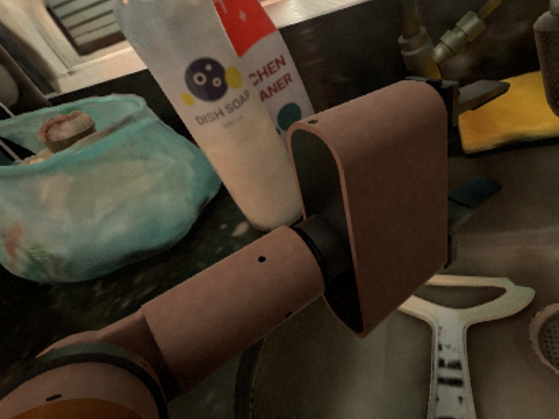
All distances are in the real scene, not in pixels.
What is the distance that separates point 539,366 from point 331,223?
262 mm

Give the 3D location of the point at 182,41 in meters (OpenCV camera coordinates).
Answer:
(-0.060, -0.106, 0.225)

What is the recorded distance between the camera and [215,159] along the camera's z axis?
0.936ft

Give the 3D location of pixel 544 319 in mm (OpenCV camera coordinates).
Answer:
(256, 104, 342)

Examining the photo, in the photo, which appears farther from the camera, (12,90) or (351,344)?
(12,90)

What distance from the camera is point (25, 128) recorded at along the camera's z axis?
0.446m

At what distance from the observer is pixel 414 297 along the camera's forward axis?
386 mm

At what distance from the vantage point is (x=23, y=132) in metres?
0.448

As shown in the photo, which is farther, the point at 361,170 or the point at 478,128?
the point at 478,128

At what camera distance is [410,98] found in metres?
0.186

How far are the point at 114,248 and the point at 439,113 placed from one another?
296mm

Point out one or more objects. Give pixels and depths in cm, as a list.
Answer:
- teal bag [117,193]: 35.0 cm
- dish soap bottle [192,52]: 23.0 cm

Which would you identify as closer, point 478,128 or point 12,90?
point 478,128

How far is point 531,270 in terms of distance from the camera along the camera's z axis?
14.32 inches

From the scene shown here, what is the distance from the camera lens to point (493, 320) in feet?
1.161

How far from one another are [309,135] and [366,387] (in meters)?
0.280

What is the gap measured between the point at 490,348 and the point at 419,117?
0.868 feet

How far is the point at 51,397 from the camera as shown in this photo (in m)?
0.108
